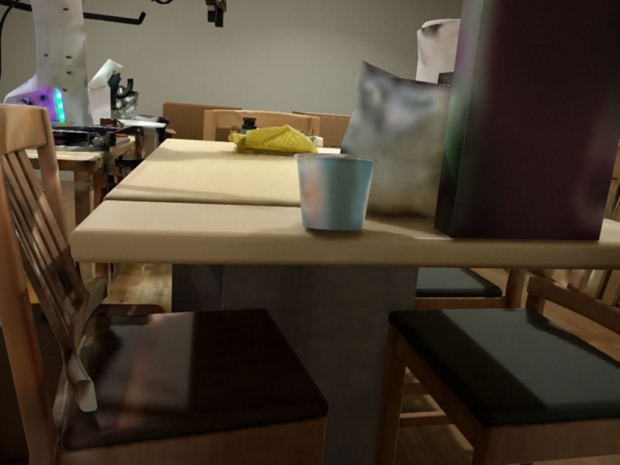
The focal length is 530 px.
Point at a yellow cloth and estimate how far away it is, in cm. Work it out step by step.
Position in the image: (269, 144)
Edge pixels: (232, 148), (308, 138)
Size in the image = sqrt((308 - 232)**2 + (148 - 138)**2) = 77 px
Real size ~ 21.4 cm
Distance = focal length * real size / size in the image = 530 * 21.4 / 77 = 147.3 cm
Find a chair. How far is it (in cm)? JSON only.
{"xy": [476, 363], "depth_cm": 95.0}
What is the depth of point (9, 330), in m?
0.59
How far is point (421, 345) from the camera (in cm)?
102.2
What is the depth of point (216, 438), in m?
0.74
